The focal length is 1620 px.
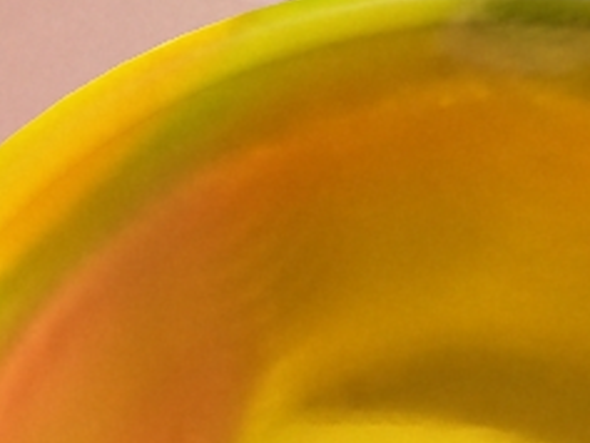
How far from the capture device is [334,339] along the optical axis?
4.16 inches

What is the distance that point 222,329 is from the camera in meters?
0.101

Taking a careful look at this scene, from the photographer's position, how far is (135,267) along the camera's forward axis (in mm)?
95

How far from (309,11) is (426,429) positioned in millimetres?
31

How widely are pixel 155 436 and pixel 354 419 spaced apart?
14mm

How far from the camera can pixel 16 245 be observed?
0.089 metres

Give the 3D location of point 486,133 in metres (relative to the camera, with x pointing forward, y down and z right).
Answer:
(0.098, -0.005, 0.012)

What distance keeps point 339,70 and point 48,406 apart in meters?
0.026

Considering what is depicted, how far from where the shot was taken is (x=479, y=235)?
0.103 m

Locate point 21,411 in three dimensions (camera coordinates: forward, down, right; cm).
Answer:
(9.2, 1.1, -1.5)

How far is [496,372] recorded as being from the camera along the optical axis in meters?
0.108

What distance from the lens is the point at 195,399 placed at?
0.333 ft

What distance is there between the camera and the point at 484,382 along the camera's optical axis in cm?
10.8

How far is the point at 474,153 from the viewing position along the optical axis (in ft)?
0.323

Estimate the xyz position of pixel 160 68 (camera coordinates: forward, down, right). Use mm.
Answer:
(90, -9, -8)
